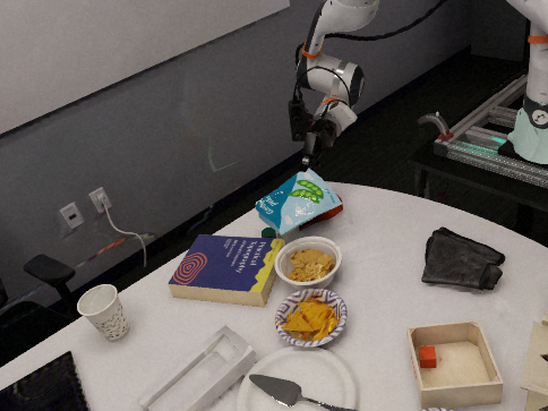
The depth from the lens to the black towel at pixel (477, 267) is 993mm.
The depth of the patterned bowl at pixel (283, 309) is 1029mm.
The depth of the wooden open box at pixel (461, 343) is 910mm.
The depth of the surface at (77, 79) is 1962mm.
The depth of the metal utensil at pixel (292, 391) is 903mm.
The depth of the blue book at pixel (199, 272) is 1161mm.
